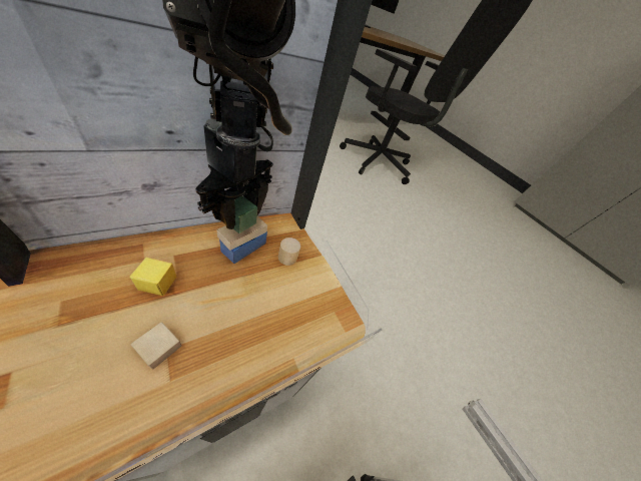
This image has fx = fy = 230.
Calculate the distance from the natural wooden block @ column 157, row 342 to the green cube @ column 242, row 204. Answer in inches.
about 6.6 inches
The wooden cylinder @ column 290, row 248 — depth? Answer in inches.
about 13.0 inches
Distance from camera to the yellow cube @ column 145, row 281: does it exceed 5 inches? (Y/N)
Y
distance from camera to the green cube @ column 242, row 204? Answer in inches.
about 11.3 inches
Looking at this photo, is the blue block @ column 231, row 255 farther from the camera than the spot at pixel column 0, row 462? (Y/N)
Y
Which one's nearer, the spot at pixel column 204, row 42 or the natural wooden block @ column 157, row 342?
the spot at pixel column 204, row 42
